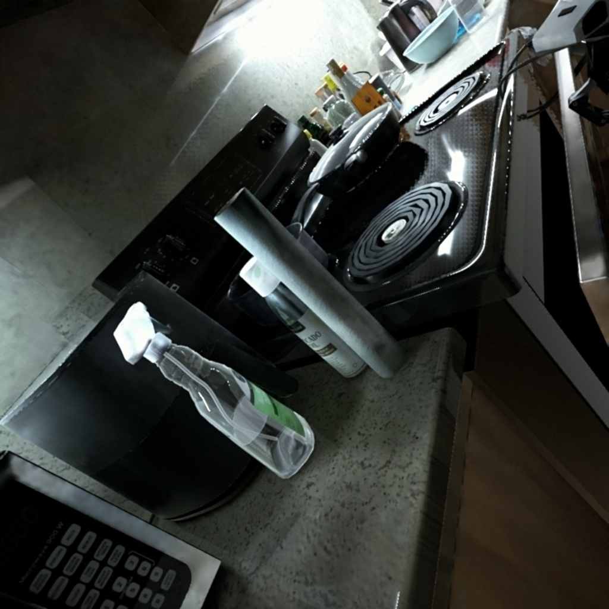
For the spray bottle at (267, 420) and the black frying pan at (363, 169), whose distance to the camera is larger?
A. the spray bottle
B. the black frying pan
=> B.
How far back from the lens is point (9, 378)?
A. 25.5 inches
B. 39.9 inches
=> A.
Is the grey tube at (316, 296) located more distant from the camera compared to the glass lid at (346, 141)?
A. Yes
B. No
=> B.
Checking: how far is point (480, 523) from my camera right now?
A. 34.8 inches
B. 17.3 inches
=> B.
